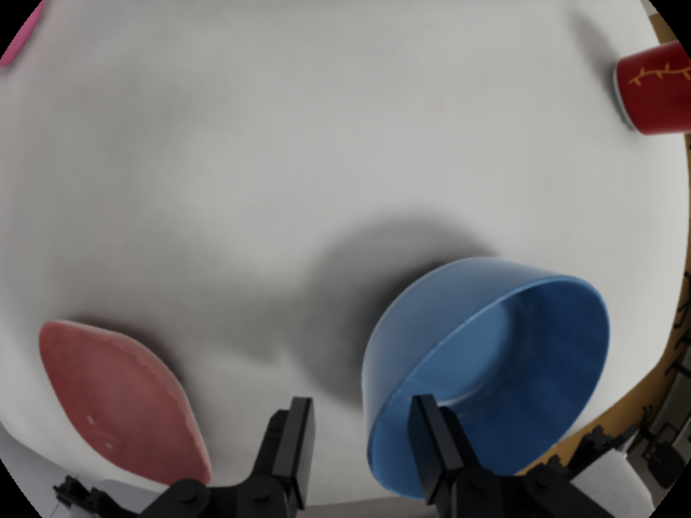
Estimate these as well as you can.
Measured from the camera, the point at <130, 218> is 0.109 m away.
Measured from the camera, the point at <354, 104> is 0.106 m away.
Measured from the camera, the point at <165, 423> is 0.132 m away.
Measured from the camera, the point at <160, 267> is 0.115 m away.
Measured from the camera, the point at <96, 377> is 0.122 m away.
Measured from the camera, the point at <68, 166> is 0.097 m away.
